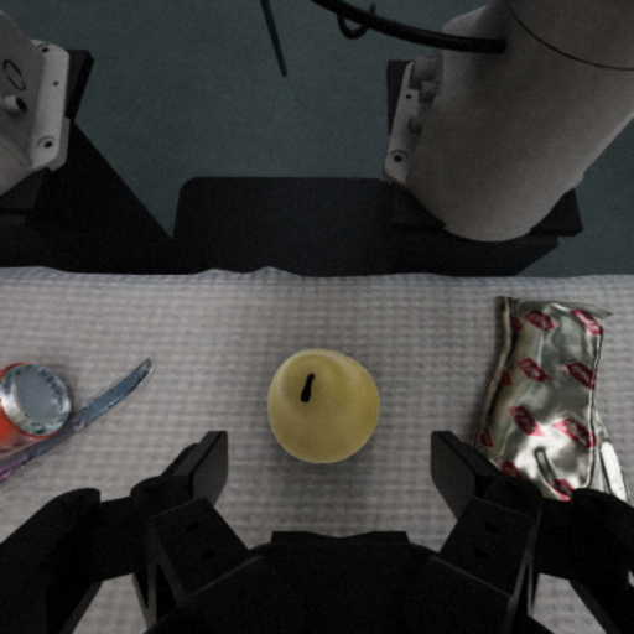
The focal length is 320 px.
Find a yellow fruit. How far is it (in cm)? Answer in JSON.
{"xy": [339, 403], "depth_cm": 16.8}
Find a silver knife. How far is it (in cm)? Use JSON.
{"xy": [114, 393], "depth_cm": 25.0}
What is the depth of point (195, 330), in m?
0.268
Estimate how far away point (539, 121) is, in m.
0.192
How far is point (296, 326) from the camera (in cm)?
26.9
